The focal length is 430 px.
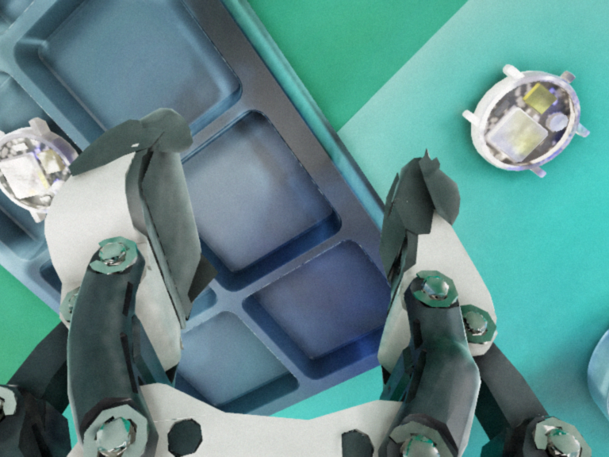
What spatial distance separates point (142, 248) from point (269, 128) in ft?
0.330

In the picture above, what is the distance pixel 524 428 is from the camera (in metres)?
0.077

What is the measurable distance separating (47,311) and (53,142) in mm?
104

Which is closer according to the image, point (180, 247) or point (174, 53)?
point (180, 247)

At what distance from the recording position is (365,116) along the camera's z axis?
0.174m

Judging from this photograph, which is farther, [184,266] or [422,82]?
[422,82]

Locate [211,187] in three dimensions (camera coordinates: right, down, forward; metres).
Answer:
(-0.041, -0.018, 0.186)

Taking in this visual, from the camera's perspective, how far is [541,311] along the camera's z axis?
218 mm

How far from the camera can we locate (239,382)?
240mm

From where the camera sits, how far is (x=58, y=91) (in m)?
0.161

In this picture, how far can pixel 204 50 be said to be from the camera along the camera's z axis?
0.525ft

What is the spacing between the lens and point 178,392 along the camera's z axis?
0.068m

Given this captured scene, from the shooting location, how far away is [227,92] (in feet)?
0.548

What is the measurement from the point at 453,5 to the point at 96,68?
136mm

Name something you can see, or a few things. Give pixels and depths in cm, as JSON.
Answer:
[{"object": "small silver component", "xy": [529, 105], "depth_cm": 16.5}]

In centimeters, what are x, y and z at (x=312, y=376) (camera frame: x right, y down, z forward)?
(0.4, 7.7, 22.2)

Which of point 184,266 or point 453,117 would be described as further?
point 453,117

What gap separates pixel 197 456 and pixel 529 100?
161 mm
